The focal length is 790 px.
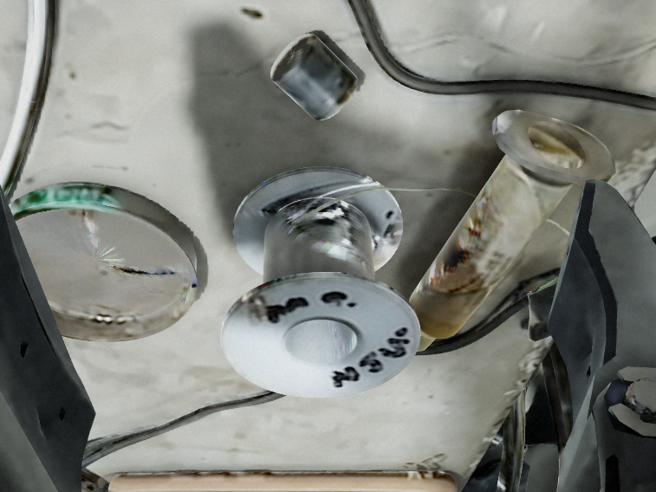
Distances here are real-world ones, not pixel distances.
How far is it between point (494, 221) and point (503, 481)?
0.65m

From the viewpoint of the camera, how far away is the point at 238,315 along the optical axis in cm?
19.8

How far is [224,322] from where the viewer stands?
0.658 feet

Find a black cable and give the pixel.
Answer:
(99, 455)

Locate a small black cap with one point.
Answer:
[317, 83]

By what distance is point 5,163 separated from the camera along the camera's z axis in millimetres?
209

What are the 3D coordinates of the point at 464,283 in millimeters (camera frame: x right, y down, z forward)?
(39, 11, 225)

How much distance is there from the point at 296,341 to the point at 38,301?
105 mm

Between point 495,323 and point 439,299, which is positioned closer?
point 439,299

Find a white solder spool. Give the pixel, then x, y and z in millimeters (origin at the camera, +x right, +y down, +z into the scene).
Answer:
[363,330], at (9, 22, 204)

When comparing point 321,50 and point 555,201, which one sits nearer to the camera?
point 321,50

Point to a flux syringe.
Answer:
[548,146]

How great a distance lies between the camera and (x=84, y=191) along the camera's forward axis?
0.704 ft

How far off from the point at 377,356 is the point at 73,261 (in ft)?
0.32

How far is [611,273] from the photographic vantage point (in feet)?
0.34

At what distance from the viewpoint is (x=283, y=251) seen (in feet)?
0.70

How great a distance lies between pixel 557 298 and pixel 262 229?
12.5cm

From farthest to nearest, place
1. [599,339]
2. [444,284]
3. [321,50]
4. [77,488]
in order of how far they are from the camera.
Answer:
[444,284] → [321,50] → [77,488] → [599,339]

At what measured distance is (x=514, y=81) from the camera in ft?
0.64

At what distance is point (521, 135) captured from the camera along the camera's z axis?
196 millimetres

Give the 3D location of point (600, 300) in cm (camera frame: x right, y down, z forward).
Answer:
(3.5, 0.7, 10.3)
